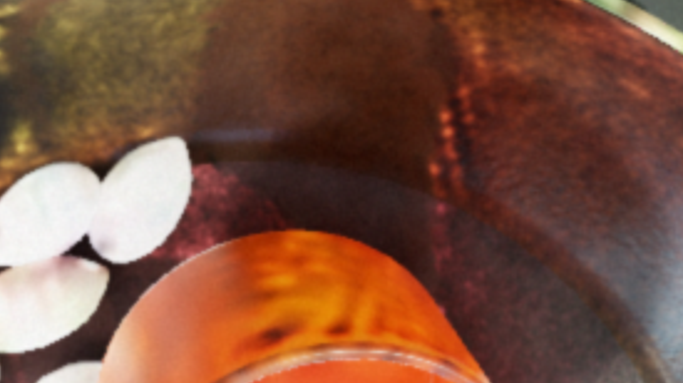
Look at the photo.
Looking through the camera, the orange measuring cup at x=281, y=349 is about 15.3 cm away.
The segment joining the point at x=80, y=319 and the orange measuring cup at x=281, y=349 has a length of 5.6 cm.
The point at x=651, y=23 has a depth from the camera of 16.0 cm.
The point at x=8, y=18 and the point at x=557, y=274 differ in depth, and the closer of them is the point at x=8, y=18.
Looking through the camera, the point at x=117, y=123 is about 19.5 cm away.
